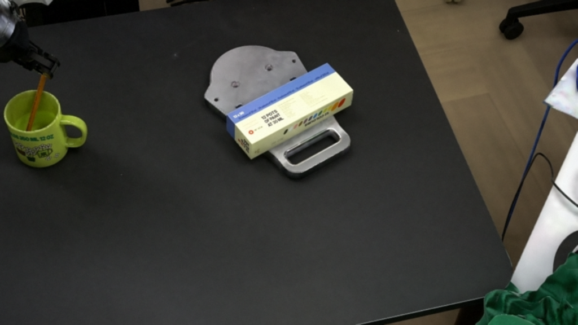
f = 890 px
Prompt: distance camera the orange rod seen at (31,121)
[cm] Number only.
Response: 142

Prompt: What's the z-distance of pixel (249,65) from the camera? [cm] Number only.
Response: 156

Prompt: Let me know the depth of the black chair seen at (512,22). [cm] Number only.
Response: 264

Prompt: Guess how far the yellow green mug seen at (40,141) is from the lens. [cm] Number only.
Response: 138

